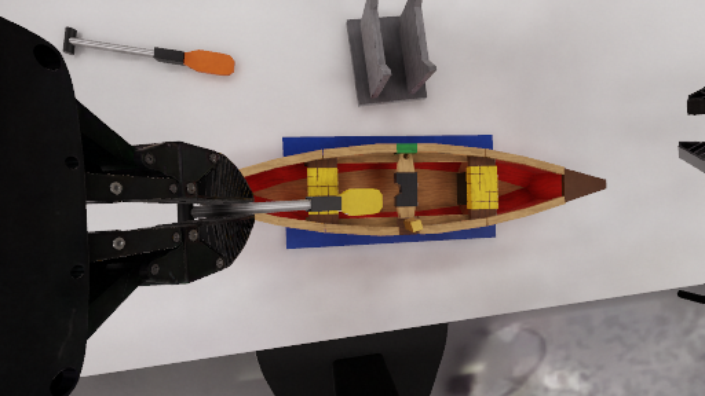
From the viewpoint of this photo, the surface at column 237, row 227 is 0.167 metres away.
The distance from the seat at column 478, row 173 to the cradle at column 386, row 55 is 0.175 metres.
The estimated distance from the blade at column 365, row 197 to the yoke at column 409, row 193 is 0.058 metres.
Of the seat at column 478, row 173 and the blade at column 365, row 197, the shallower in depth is the blade.
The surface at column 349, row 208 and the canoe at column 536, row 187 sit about 0.246 metres from each other.
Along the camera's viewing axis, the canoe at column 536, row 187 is 0.353 metres out.
